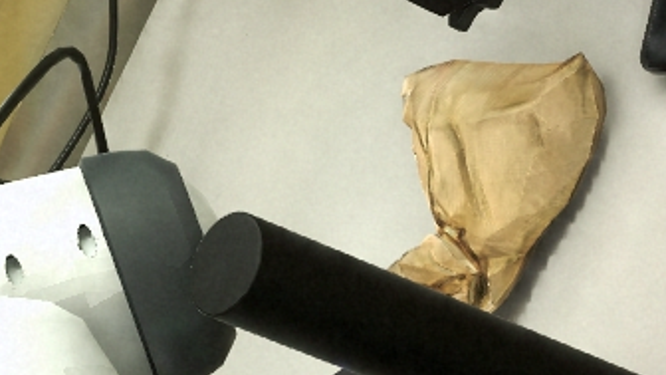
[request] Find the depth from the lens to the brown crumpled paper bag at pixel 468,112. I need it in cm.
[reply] 232 centimetres
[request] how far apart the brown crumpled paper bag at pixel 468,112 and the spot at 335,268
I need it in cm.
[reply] 116 centimetres
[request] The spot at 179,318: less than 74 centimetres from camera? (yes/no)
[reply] no
